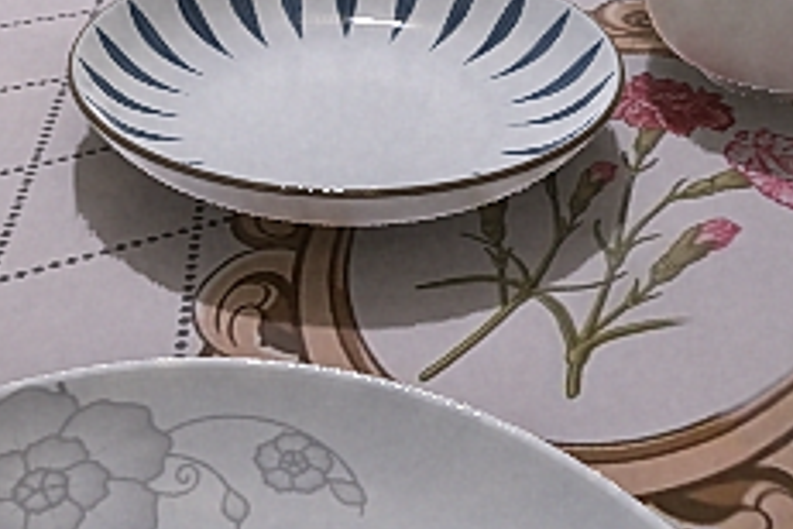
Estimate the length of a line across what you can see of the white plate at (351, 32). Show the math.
Real span ~ 17.8 cm
Opposite edges: (68, 87), (623, 87)
Apparent span = 623 - 68 = 555 px
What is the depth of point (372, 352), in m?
0.276
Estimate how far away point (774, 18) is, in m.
0.348
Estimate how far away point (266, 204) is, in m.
0.289
